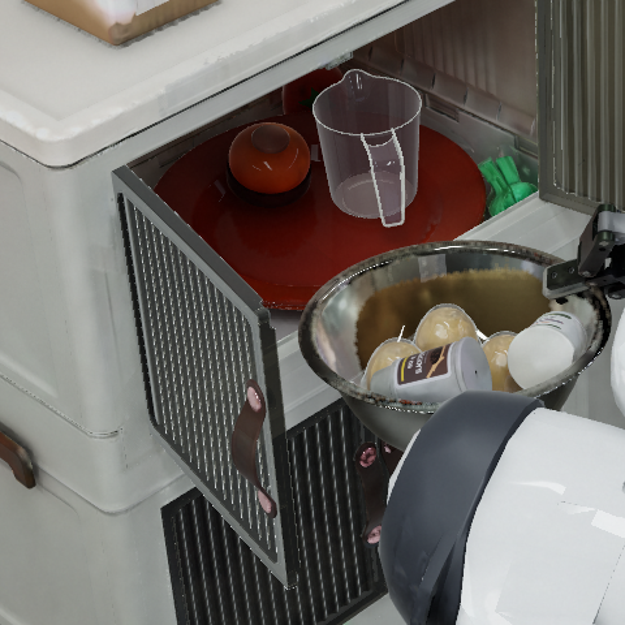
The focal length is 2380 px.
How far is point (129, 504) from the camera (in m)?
1.566
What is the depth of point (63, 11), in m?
1.534
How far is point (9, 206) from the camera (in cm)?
147.4
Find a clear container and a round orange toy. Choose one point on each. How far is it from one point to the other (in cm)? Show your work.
Clear container: pixel (360, 177), depth ≈ 178.6 cm
Round orange toy: pixel (253, 160), depth ≈ 181.2 cm
Offset in the image plane ≈ 8.4 cm
Depth offset = 181.2 - 178.6 = 2.6 cm
Total distance = √(offset in the image plane² + depth offset²) = √(8.4² + 2.6²) = 8.8 cm
